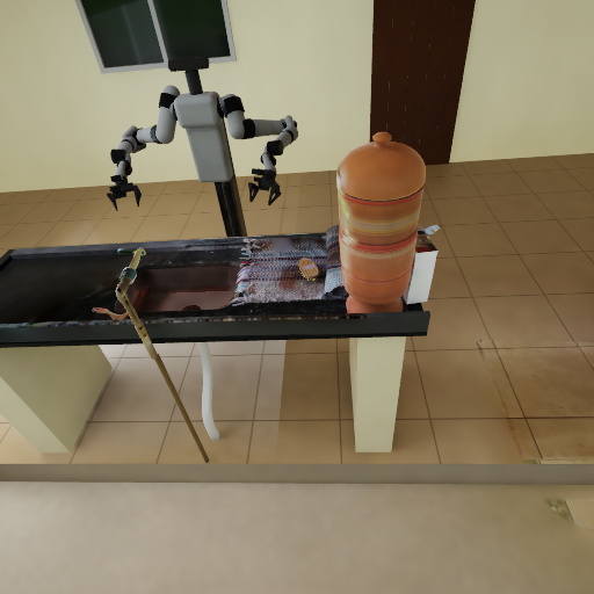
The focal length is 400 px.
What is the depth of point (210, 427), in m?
1.864
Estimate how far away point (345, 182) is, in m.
1.029
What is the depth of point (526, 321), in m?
2.352
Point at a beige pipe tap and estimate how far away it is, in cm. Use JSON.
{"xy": [131, 275], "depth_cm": 123.0}
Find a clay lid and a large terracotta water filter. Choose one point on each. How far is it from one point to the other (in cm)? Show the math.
Clay lid: pixel (379, 159), depth ≈ 98.8 cm
Large terracotta water filter: pixel (392, 238), depth ≈ 107.9 cm
Gap across the image ≈ 18.9 cm
Depth gap = 107.9 - 98.8 = 9.1 cm
Distance = √(gap across the image² + depth gap²) = √(18.9² + 9.1²) = 21.0 cm
